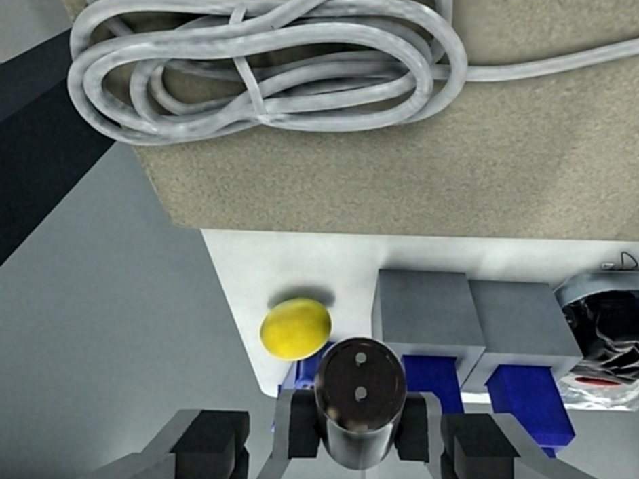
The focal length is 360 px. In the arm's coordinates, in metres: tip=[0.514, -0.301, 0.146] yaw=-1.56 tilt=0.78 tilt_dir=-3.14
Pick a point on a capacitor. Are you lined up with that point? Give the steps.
Capacitor: at (368, 431)
Going straight down, the gripper lands at: (351, 130)
Gap right in the image: about 0.006 m
Gap up in the image: about -0.018 m
Image right, in the arm's axes = (cos(yaw), sin(yaw)) = (cos(-1.56), sin(-1.56)) = (0.011, -1.000)
Image up, in the arm's axes = (-sin(yaw), cos(yaw)) = (1.000, 0.011)
Move = gap right * image right + gap up * image up = 0.006 * (0.011, -1.000) + (-0.018) * (1.000, 0.011) = (-0.018, -0.006) m
New position = tip + move = (0.514, -0.301) + (-0.018, -0.006) = (0.496, -0.307) m
Distance to move = sqrt((-0.018)^2 + (-0.006)^2) = 0.019 m
Lined up (within 0.02 m)? 0.019 < 0.02, so yes
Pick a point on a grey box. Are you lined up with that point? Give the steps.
Grey box: at (436, 323)
Going straight down, the gripper lands at: (351, 130)
Gap right in the image: about 0.080 m
Gap up in the image: about -0.205 m
Image right, in the arm's axes = (cos(yaw), sin(yaw)) = (cos(-1.56), sin(-1.56)) = (0.011, -1.000)
Image up, in the arm's axes = (-sin(yaw), cos(yaw)) = (1.000, 0.011)
Move = gap right * image right + gap up * image up = 0.080 * (0.011, -1.000) + (-0.205) * (1.000, 0.011) = (-0.204, -0.082) m
New position = tip + move = (0.514, -0.301) + (-0.204, -0.082) = (0.310, -0.383) m
Distance to move = sqrt((-0.204)^2 + (-0.082)^2) = 0.220 m
Lined up (within 0.02 m)? 0.220 >= 0.02, so no
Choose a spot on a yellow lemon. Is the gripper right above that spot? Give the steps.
Yellow lemon: at (292, 333)
Going straight down, the gripper lands at: (351, 130)
Gap right in the image: about -0.057 m
Gap up in the image: about -0.246 m
Image right, in the arm's axes = (cos(yaw), sin(yaw)) = (cos(-1.56), sin(-1.56)) = (0.011, -1.000)
Image up, in the arm's axes = (-sin(yaw), cos(yaw)) = (1.000, 0.011)
Move = gap right * image right + gap up * image up = -0.057 * (0.011, -1.000) + (-0.246) * (1.000, 0.011) = (-0.247, 0.054) m
New position = tip + move = (0.514, -0.301) + (-0.247, 0.054) = (0.267, -0.247) m
Distance to move = sqrt((-0.247)^2 + 0.054^2) = 0.253 m
Lined up (within 0.02 m)? 0.253 >= 0.02, so no
